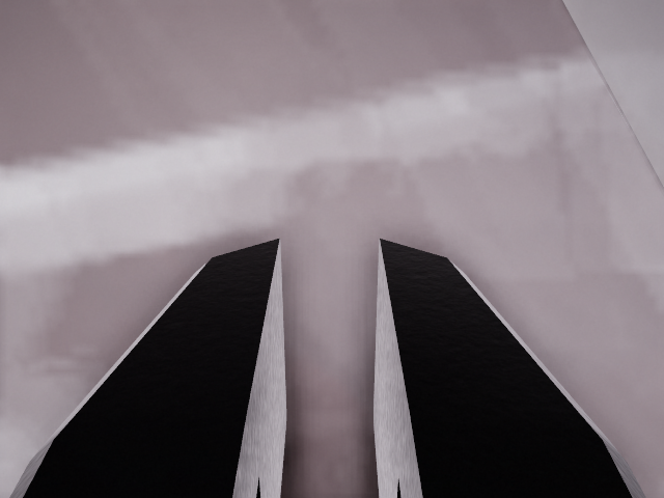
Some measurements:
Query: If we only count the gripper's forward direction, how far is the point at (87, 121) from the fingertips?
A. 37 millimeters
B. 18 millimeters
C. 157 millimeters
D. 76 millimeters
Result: A.
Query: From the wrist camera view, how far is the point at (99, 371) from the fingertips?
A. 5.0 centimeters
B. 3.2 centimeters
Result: B.
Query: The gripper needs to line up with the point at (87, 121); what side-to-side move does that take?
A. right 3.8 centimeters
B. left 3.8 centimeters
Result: B.
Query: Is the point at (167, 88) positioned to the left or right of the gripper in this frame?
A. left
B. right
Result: A.
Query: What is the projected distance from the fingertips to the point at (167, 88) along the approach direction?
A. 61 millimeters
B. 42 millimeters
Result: B.
